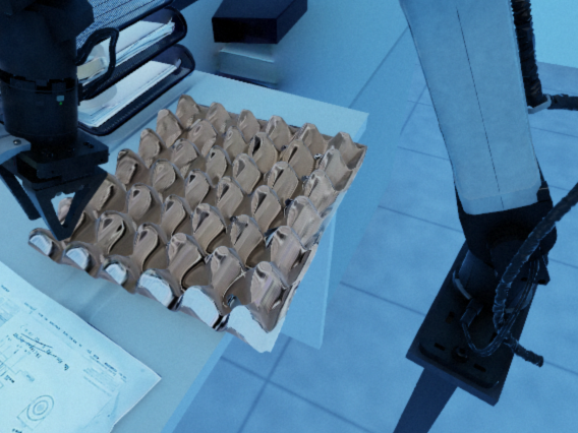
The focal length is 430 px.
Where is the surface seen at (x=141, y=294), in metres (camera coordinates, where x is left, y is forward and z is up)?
(0.157, 0.451, -0.083)

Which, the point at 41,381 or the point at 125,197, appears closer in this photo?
the point at 41,381

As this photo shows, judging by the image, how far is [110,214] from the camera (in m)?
0.482

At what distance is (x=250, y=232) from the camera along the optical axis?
0.474m

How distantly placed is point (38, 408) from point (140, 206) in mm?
237

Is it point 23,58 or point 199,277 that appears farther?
point 199,277

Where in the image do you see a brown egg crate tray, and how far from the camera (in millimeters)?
(170, 249), 454 millimeters

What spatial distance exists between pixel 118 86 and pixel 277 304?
0.485 metres

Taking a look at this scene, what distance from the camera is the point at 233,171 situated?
0.564 meters

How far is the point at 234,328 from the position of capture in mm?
394

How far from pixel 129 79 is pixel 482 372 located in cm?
66.0

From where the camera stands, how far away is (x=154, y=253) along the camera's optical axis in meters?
0.478

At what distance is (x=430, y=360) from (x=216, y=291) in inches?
8.40

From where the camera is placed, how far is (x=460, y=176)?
1.060 ft

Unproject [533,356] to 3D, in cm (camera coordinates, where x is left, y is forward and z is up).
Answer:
(-20.5, 37.6, -11.8)

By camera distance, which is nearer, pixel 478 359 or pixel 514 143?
pixel 514 143

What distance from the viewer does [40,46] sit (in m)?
0.307

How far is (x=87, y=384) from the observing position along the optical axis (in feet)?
1.267
